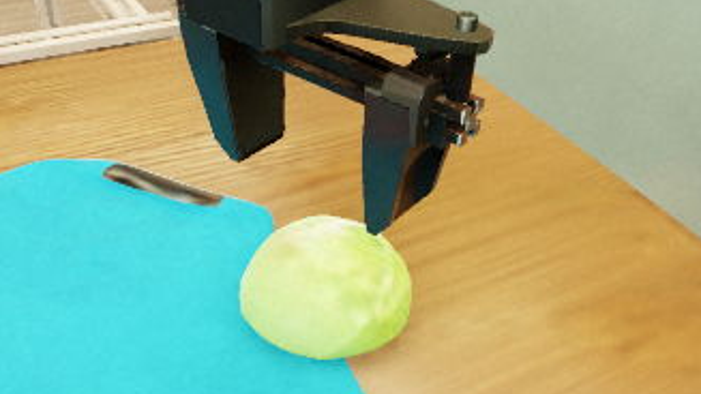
Do you know how wide the light green cabbage located at x=309, y=296 is? Use centimeters. Digits only.
6
